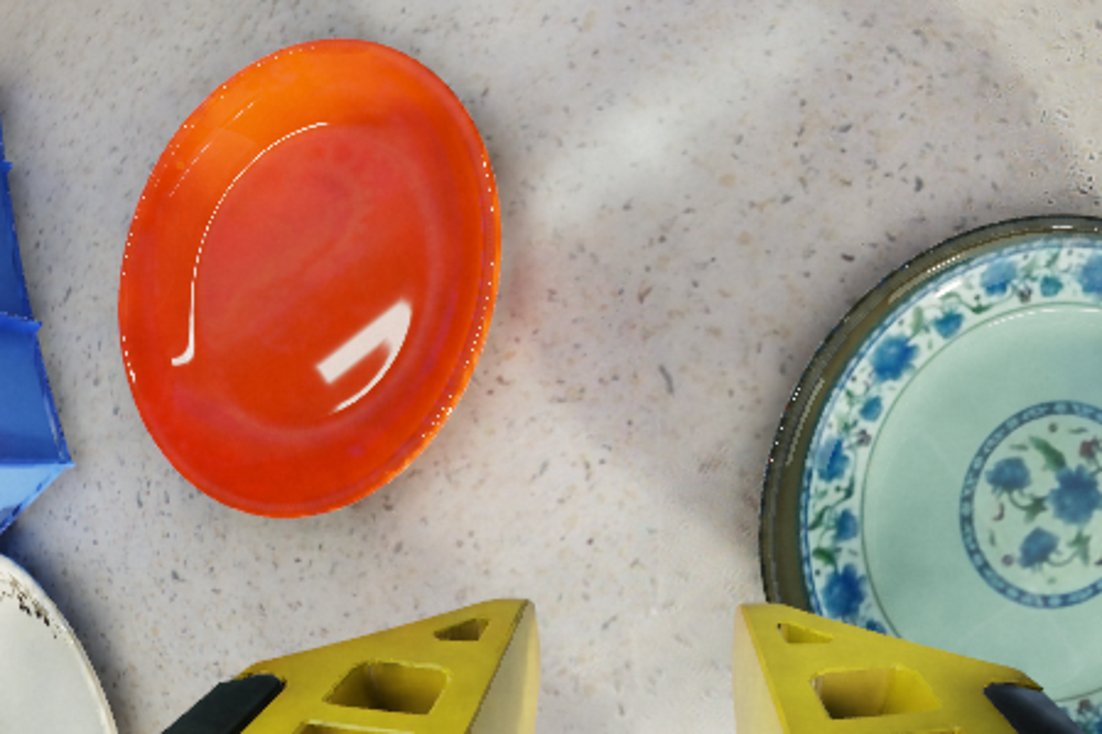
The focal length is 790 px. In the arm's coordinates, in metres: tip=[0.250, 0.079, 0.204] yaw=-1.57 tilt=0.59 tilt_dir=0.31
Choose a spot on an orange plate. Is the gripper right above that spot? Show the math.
Orange plate: at (352, 271)
Going straight down, the gripper lands at: (727, 530)
Offset right in the image ≈ -0.113 m
Offset up in the image ≈ 0.074 m
Image right, in the arm's axes = (cos(yaw), sin(yaw)) = (cos(-1.57), sin(-1.57)) = (0.001, -1.000)
Image up, in the arm's axes = (-sin(yaw), cos(yaw)) = (1.000, 0.001)
Move = offset right · image right + offset up · image up = -0.113 · (0.001, -1.000) + 0.074 · (1.000, 0.001) = (0.074, 0.113) m
Target = tip + move = (0.250, 0.079) + (0.074, 0.113) = (0.324, 0.192) m
Distance to move = √(0.074² + 0.113²) = 0.135 m
Lined up (within 0.02 m)? 0.135 ≥ 0.02, so no
